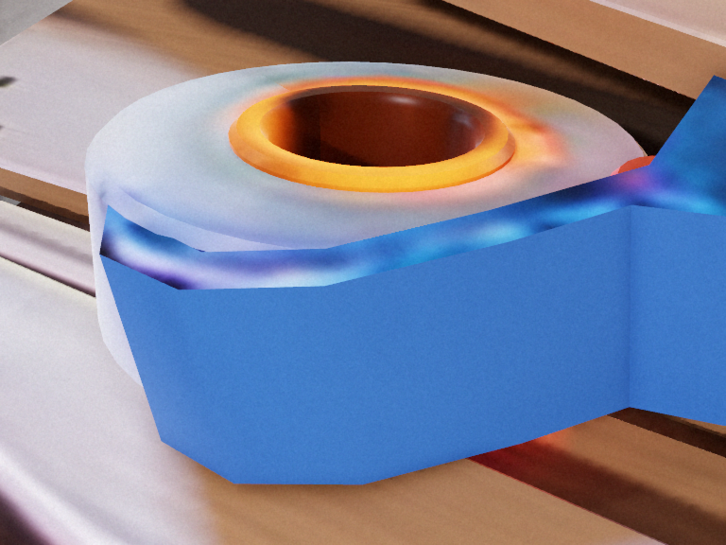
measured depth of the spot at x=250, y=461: 22.9cm.
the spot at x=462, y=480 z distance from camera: 22.8cm.
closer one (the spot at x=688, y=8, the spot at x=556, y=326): The spot at x=556, y=326.
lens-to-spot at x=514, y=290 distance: 20.9cm.
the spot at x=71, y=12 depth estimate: 54.5cm.
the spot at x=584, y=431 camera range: 26.8cm.
